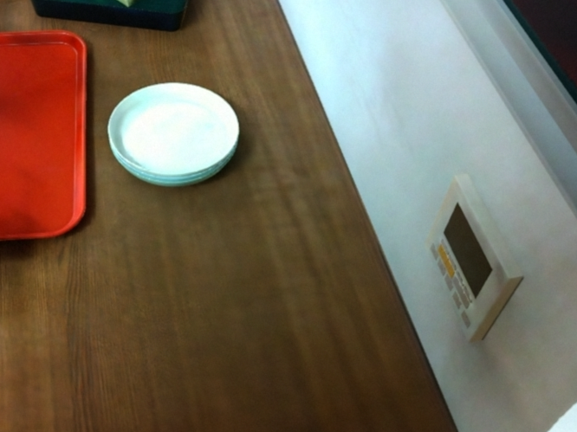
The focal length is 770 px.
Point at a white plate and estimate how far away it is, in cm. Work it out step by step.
Position in the image: (199, 126)
Edge pixels: (108, 130), (238, 130)
Size in the image = 238 - 108 = 130 px
True size ~ 18.5 cm
Depth = focal length * true size / size in the image = 770 * 18.5 / 130 = 109.6 cm
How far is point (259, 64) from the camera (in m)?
1.226
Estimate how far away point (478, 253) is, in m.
0.718
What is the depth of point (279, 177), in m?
1.080
